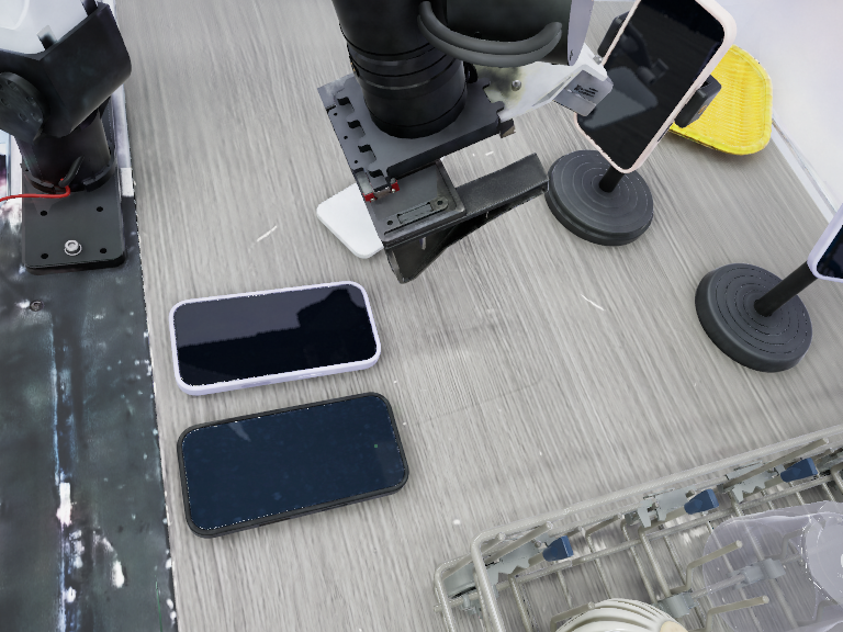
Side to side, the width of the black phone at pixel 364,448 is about 7.7 cm.
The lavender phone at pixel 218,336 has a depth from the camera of 49.1 cm.
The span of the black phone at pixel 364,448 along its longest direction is 15.1 cm.
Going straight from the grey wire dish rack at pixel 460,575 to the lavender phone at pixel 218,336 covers 24.1 cm.
